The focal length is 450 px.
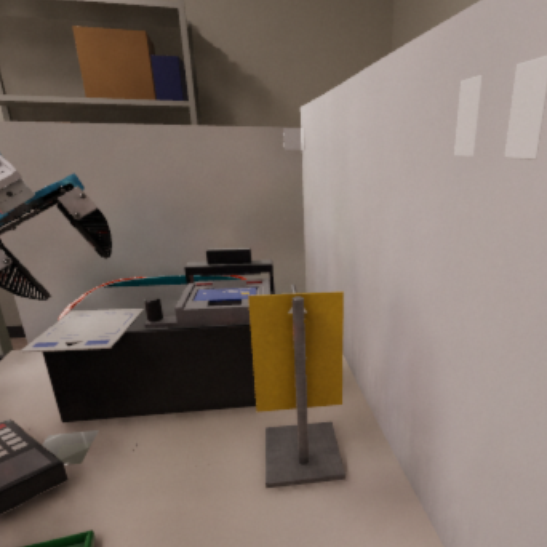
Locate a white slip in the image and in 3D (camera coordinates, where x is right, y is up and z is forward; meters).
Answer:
(74, 323), at (-0.254, -0.079, 0.655)

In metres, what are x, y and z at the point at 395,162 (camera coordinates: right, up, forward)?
(0.135, 0.111, 0.475)

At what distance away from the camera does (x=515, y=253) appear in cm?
26.0

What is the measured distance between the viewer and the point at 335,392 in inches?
19.87

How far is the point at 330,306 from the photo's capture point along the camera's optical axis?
0.479 m

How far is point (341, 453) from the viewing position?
527 millimetres

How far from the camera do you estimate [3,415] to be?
0.691 metres

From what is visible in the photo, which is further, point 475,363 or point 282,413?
point 282,413

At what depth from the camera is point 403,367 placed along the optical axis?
18.49 inches

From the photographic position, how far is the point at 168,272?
4.005 ft

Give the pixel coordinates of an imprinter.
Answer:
(187,317)

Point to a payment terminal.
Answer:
[5,467]

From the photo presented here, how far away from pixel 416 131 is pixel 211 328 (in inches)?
14.15

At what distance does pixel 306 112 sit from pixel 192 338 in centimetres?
65.7

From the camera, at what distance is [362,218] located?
0.622 metres

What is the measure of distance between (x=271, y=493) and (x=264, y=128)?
2.923 ft

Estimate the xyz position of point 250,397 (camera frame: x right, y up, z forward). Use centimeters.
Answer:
(-2.5, -18.7, 64.6)

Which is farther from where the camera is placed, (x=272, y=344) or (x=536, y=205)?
(x=272, y=344)

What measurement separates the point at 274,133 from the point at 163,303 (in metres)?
0.595

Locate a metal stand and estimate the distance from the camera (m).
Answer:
(285,450), 0.532 m
